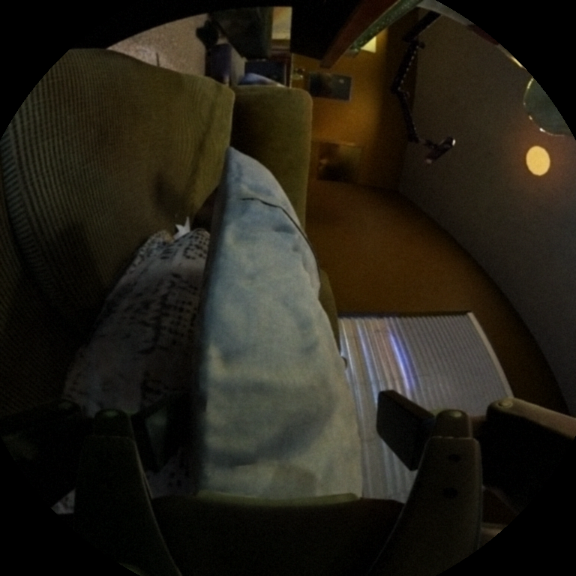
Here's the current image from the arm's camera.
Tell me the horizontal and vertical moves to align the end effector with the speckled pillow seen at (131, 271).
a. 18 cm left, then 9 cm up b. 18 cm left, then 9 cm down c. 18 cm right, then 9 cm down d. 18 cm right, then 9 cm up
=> a
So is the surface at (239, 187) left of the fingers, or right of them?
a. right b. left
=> b
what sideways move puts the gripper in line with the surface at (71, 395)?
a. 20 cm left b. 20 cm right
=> a
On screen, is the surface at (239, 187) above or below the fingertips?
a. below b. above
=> b
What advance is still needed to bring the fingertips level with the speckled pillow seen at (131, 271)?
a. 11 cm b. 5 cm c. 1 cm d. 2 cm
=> a
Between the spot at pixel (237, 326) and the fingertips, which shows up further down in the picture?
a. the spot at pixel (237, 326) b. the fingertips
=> b
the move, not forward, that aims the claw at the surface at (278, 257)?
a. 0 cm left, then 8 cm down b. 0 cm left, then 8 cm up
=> b
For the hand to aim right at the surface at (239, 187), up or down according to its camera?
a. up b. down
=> a
